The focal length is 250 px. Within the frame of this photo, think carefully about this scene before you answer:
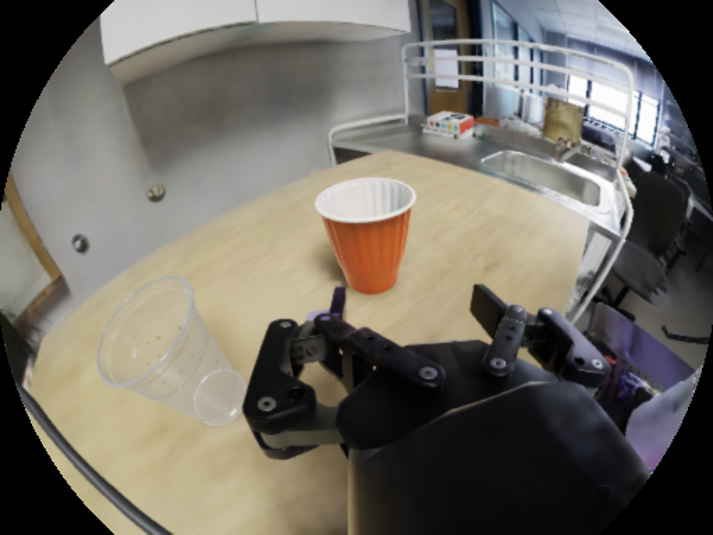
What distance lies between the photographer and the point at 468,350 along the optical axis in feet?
0.29

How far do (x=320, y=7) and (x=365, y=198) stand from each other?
2.241 ft

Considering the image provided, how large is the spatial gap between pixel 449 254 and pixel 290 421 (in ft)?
1.01

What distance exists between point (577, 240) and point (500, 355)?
42.7 centimetres

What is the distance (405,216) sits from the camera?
223mm

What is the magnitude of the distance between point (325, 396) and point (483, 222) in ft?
1.18

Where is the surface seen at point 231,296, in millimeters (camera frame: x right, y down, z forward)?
(-170, 39, 309)

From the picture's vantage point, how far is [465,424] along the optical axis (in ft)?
0.11

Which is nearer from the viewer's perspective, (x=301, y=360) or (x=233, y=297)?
(x=301, y=360)

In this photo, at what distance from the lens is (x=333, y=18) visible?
0.47 metres

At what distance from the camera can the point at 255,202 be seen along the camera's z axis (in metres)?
0.55

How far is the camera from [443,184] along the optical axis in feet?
1.67

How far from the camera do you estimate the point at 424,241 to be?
1.161ft

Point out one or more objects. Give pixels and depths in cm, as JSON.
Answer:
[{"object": "orange cup", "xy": [355, 227], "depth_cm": 21.0}, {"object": "transparent cup", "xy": [153, 316], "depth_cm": 16.3}]

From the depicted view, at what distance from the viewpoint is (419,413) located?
2.45 inches

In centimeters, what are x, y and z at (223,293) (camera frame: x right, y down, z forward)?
(-18.8, 3.6, 31.5)

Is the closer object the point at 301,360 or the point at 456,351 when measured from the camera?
the point at 456,351

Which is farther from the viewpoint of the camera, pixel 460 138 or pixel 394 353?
pixel 460 138
